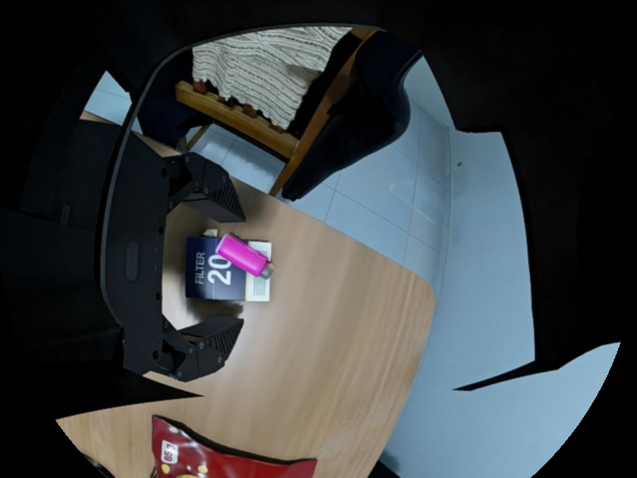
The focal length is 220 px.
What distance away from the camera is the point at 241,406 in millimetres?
189

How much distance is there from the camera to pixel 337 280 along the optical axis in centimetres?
26.2

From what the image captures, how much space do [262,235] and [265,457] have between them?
296 millimetres

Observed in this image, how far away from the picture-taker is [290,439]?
0.660ft

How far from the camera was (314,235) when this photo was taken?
0.844 ft

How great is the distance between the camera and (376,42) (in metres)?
0.186

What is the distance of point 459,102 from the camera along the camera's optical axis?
0.018 meters

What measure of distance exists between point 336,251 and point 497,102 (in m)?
0.255

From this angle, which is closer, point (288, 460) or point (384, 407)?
point (288, 460)

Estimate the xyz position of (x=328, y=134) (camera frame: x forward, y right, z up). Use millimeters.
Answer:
(379, 19, 194)

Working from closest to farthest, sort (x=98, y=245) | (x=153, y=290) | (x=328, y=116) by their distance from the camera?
(x=98, y=245)
(x=153, y=290)
(x=328, y=116)

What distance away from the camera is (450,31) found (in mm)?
14

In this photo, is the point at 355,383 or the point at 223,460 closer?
the point at 223,460

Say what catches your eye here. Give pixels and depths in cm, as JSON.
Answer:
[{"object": "pink lighter", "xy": [232, 254], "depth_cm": 18.5}, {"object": "wooden chair", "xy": [200, 102], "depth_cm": 41.6}]

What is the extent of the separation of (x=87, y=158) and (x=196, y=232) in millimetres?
182

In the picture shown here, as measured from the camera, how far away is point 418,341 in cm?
30.8

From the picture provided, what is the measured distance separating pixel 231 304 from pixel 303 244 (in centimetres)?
10.3

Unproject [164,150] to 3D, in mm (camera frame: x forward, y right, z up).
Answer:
(193, -175, 100)
